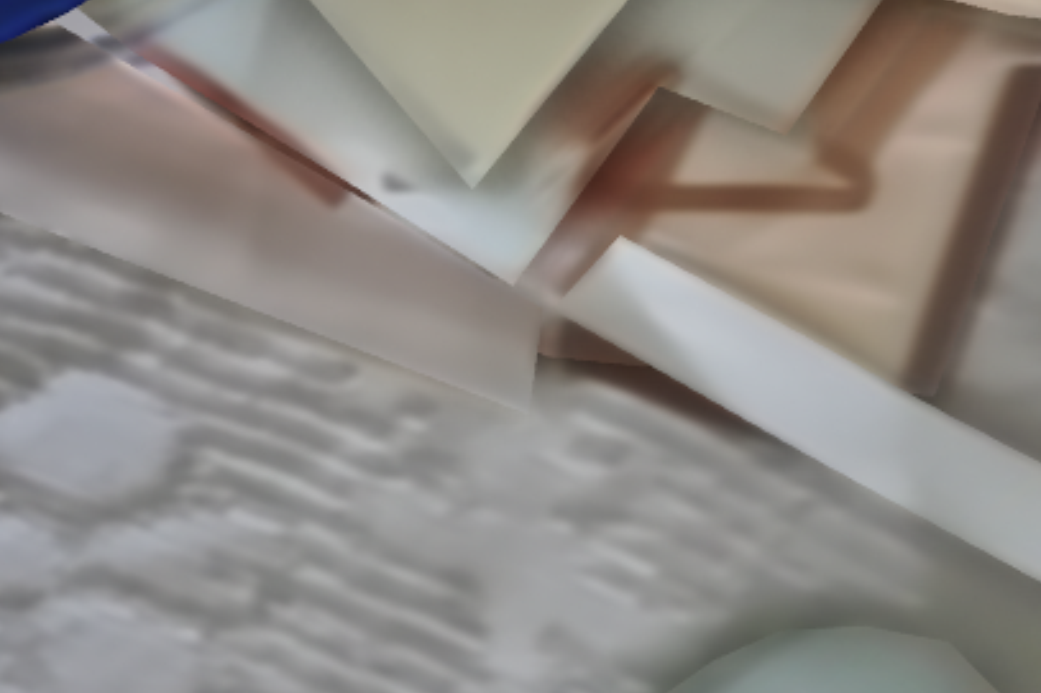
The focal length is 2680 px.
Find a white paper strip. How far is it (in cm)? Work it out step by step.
Location: (776, 379)
Endpoints: (929, 521), (978, 429)
Size in pixels = √((978 - 929)² + (521 - 429)²) = 104 px
Real size ≈ 1.9 cm
Distance from the camera = focal length · real size / size in pixels = 2680 · 1.9 / 104 = 49.0 cm
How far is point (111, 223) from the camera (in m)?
0.496
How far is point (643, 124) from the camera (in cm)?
49.8
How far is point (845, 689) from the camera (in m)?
0.473
